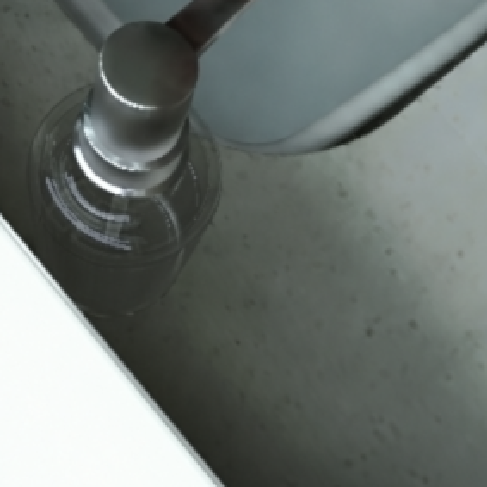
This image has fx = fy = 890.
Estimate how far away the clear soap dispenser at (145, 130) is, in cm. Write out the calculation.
Real size ≈ 5.8 cm
Edges: (51, 108), (216, 147)
Size in pixels = sqrt((216 - 51)^2 + (147 - 108)^2) = 170 px
Depth = focal length * real size / size in pixels = 890 * 5.8 / 170 = 30.4 cm
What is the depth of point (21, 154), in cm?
42.3
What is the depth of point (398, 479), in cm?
42.0
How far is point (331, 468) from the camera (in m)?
0.416
